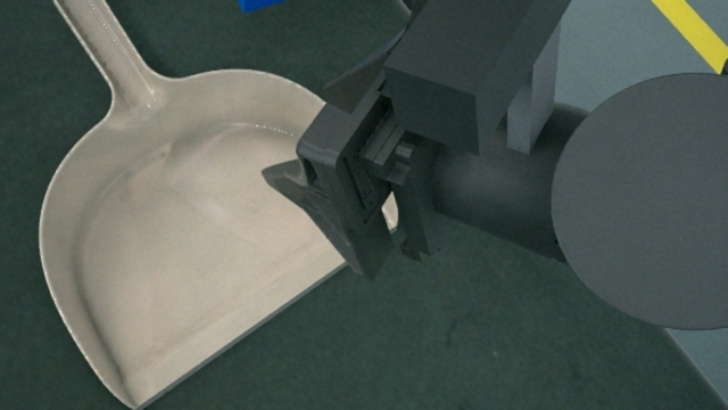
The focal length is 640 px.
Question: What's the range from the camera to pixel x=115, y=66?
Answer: 438 mm

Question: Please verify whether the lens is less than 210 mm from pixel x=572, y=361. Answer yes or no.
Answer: no

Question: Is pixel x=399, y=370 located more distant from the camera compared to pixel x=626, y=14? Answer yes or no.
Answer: no

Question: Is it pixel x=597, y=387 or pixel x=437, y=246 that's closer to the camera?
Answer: pixel x=437, y=246

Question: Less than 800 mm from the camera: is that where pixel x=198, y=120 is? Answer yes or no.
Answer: yes

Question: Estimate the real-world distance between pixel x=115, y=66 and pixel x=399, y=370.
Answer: 289 mm

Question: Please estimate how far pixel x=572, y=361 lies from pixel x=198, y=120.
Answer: 335 mm

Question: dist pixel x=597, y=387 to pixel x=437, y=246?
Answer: 278 mm

